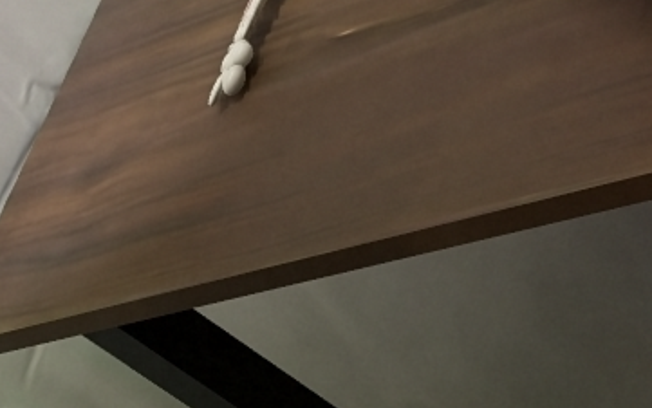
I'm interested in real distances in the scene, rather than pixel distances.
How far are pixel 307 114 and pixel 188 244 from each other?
9.0 cm

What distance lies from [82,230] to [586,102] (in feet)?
1.310

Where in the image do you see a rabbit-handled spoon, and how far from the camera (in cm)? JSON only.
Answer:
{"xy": [230, 85], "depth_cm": 136.5}

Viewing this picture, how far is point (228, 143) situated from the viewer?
53.14 inches

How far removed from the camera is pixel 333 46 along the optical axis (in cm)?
132.3

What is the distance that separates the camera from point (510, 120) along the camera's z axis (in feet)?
3.779

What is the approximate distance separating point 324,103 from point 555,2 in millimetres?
161

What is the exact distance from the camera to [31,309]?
1416mm

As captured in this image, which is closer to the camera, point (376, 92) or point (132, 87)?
point (376, 92)

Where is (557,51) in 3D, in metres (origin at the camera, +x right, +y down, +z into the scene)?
(0.102, -0.068, 1.154)

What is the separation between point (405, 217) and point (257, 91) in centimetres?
20.9

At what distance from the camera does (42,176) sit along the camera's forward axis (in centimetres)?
150.7

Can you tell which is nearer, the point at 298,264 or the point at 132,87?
the point at 298,264

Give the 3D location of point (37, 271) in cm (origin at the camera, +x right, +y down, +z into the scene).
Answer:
(-15.7, 3.7, 143.8)

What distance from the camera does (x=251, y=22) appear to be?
138.3 cm

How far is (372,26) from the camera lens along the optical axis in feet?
4.271

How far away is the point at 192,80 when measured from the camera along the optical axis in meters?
1.427
